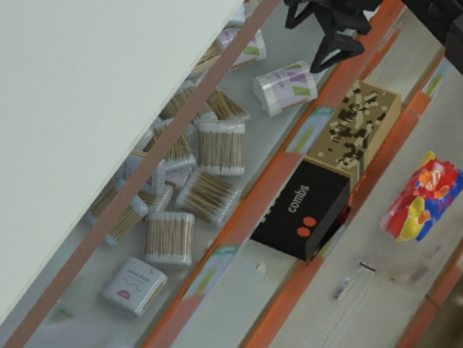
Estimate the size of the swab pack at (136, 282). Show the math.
Actual size ≈ 7.6 cm
Opposite edges: (117, 309), (149, 265)
Size in pixels = √((149 − 117)² + (309 − 265)²) = 54 px
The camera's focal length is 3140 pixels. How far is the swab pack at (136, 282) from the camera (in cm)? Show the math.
Distance = focal length × actual size / size in pixels = 3140 × 7.6 / 54 = 441.9 cm
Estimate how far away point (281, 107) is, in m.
4.413
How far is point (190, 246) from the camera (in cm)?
426.8
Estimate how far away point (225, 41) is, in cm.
444.7
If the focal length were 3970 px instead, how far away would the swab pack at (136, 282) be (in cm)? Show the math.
Distance = focal length × actual size / size in pixels = 3970 × 7.6 / 54 = 558.7 cm
